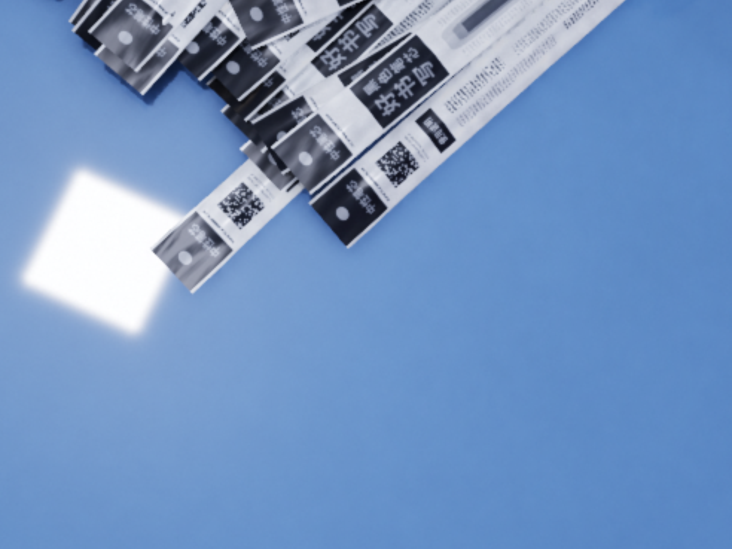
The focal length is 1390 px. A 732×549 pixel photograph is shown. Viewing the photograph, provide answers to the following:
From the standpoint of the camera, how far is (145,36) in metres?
0.56

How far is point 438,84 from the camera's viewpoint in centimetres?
57.9

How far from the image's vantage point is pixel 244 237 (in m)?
0.58

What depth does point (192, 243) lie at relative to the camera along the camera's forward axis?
574 millimetres

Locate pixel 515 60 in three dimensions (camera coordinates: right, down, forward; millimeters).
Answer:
(64, -91, 589)

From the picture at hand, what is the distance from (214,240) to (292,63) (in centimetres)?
8.0

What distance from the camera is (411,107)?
1.891ft

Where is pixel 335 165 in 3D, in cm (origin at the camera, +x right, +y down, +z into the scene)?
(-1.3, -4.4, 57.0)

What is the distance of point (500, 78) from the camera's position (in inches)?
23.16

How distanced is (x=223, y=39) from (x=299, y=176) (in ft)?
0.21

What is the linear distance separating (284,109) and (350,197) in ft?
0.15

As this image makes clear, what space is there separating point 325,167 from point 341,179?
11 millimetres

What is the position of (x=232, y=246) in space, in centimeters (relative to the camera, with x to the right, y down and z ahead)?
(-5.5, -1.2, 57.6)

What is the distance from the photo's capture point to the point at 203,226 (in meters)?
0.57

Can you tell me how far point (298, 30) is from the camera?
0.57 metres

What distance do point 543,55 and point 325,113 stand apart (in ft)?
0.33

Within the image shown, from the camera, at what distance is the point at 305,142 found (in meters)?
0.57
